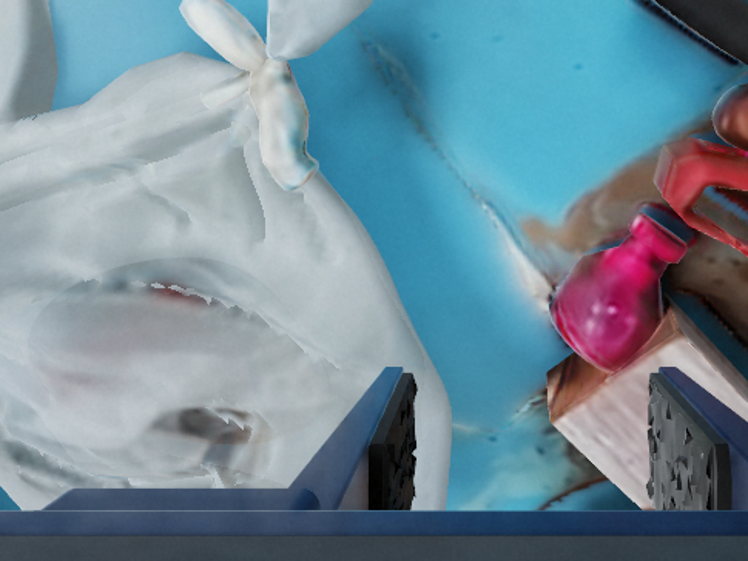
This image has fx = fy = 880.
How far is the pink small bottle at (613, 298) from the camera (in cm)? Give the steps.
Real size ≈ 4.6 cm
Endpoints: (575, 351), (667, 228)
Size in pixels = √((667 - 575)² + (351 - 228)²) = 154 px
Depth = focal length · real size / size in pixels = 880 · 4.6 / 154 = 26.3 cm
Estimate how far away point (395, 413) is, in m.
0.142
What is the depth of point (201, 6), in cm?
20.4
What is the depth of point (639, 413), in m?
0.267
